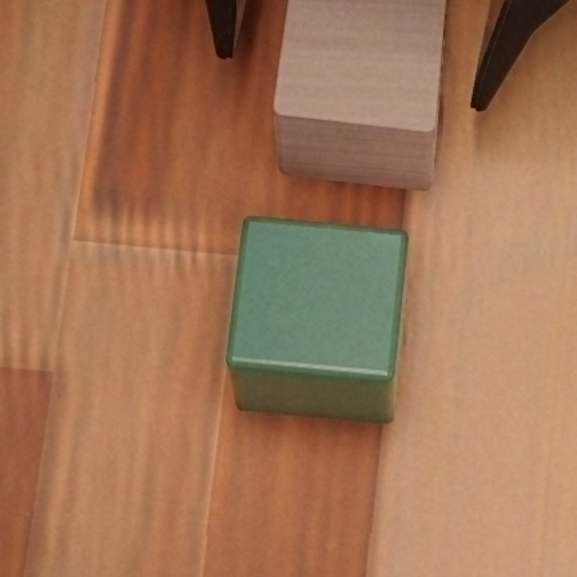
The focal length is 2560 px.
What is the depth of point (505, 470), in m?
0.469
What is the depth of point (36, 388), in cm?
46.9
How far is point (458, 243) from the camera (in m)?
0.483
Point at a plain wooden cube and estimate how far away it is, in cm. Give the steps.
Pixel: (329, 102)
Edge pixels: (276, 81), (439, 96)
Size in the image = √((439 − 276)² + (96 − 81)²) = 164 px
Physical size ≈ 2.9 cm
Distance = focal length × physical size / size in the image = 2560 × 2.9 / 164 = 45.3 cm
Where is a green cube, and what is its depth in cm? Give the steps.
Pixel: (353, 303)
Edge pixels: (231, 311), (403, 327)
Size in the image = √((403 − 231)² + (327 − 311)²) = 173 px
Physical size ≈ 3.0 cm
Distance = focal length × physical size / size in the image = 2560 × 3.0 / 173 = 44.4 cm
